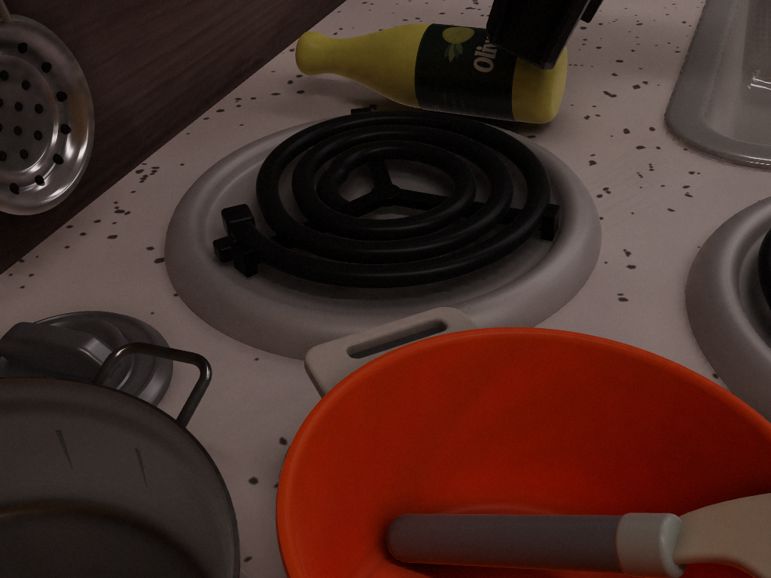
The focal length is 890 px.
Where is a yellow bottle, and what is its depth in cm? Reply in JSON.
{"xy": [481, 74], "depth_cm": 32.7}
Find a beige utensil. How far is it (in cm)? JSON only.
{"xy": [662, 557], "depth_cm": 13.7}
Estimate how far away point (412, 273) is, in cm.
24.8
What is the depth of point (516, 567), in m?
0.156
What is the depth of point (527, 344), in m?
0.169
